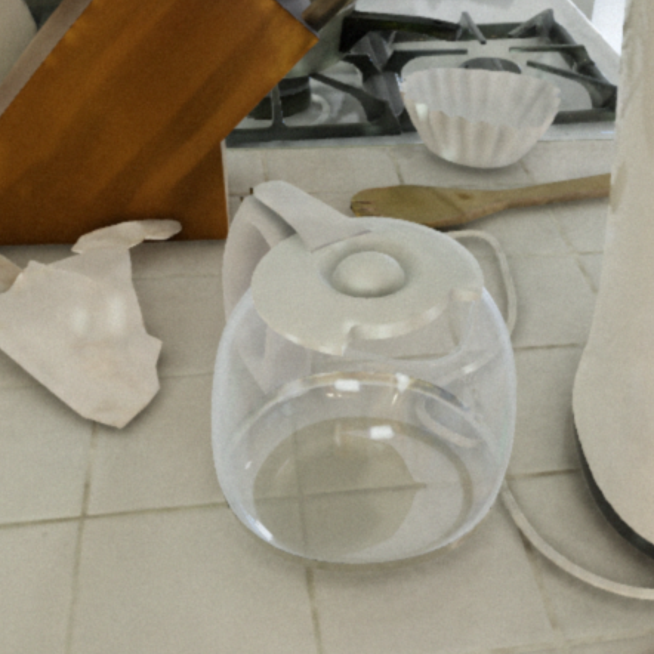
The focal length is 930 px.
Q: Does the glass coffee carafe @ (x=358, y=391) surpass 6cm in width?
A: yes
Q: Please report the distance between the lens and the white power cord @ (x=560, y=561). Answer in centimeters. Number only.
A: 46.3
